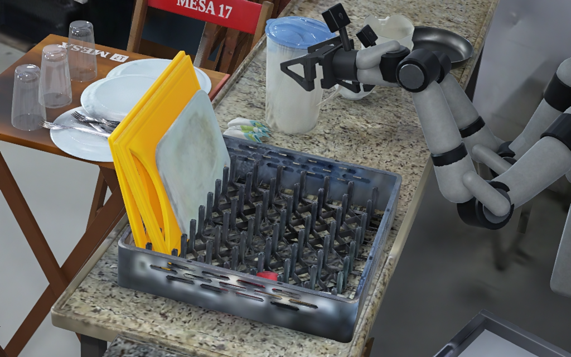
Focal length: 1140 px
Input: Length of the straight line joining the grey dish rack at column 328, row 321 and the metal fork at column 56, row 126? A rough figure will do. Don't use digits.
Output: Three feet
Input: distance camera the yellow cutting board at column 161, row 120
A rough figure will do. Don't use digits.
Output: Eight feet
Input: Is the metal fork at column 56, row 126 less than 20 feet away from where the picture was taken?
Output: Yes
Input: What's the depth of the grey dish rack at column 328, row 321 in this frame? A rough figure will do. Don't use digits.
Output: Seven feet
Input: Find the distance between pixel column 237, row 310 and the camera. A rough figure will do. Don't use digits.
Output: Seven feet
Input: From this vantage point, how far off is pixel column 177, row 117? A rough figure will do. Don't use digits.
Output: Eight feet
